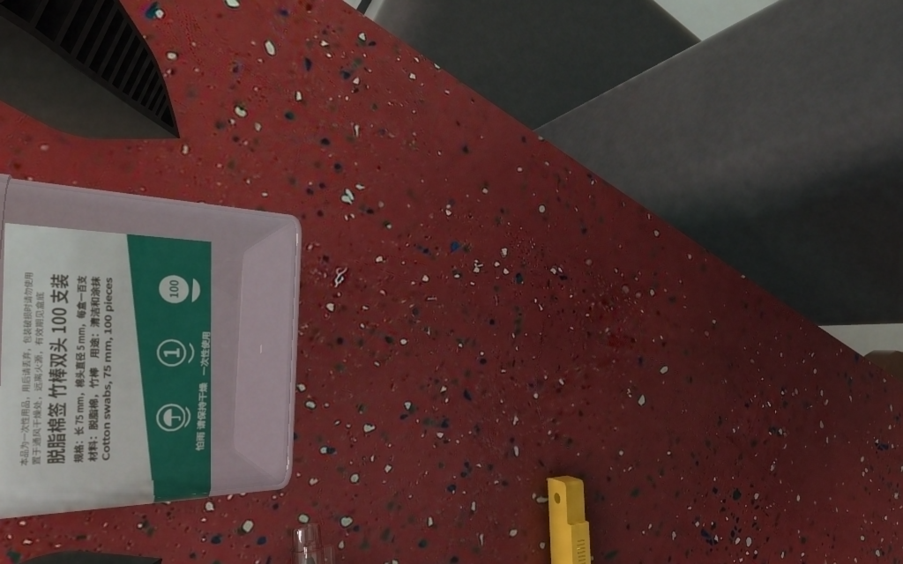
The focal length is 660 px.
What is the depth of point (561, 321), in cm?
27.5
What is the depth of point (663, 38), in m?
0.73
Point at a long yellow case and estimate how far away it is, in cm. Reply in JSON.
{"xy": [565, 499], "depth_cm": 25.4}
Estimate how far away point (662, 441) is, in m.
0.29
